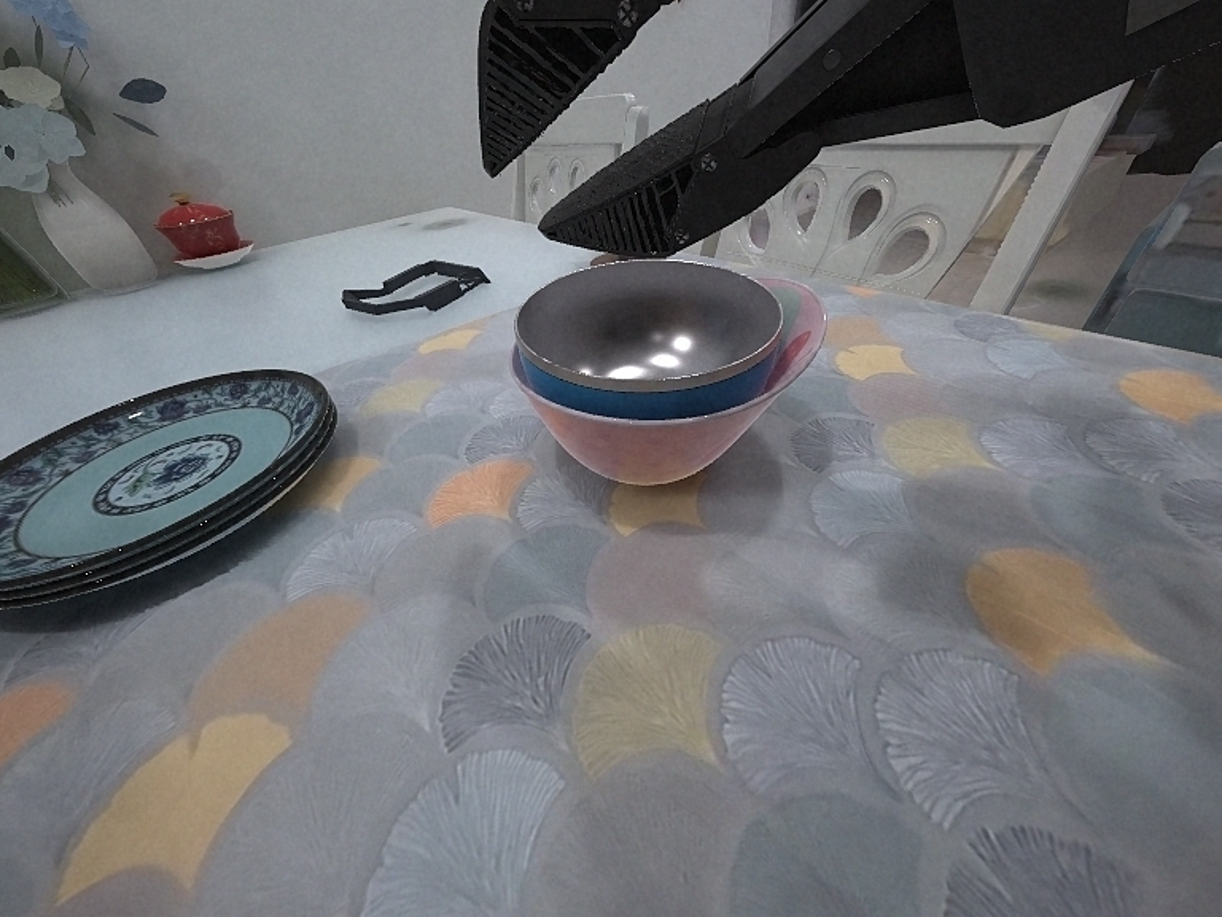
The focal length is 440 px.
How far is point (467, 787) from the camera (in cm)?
13.5
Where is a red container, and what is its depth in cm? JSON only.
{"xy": [194, 214], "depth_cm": 67.4}
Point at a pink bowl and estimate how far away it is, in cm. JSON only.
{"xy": [799, 343], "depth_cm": 19.7}
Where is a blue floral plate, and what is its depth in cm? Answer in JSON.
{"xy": [142, 473], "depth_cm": 25.4}
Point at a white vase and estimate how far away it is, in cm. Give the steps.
Pixel: (113, 252)
Opposite edges: (62, 256), (114, 210)
Apparent span = √((114 − 62)² + (256 − 210)²) = 69 px
True span ≈ 9.5 cm
Depth = focal length × true span ÷ apparent span = 440 × 9.5 ÷ 69 = 60.6 cm
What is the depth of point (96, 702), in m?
0.167
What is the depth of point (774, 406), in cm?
27.4
